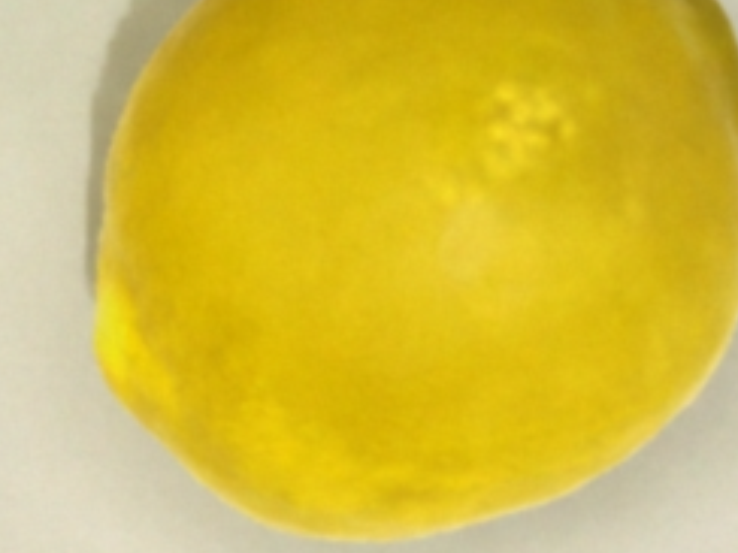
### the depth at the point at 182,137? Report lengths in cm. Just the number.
26.5

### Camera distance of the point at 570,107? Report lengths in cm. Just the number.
25.6

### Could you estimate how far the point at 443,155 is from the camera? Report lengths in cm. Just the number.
25.3

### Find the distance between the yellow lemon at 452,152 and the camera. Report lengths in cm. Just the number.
25.4

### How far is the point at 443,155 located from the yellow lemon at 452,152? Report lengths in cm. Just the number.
0.1

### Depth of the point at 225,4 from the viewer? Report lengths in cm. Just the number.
27.0

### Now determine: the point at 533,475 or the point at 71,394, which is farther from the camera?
point at 71,394

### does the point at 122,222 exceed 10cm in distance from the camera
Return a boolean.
true

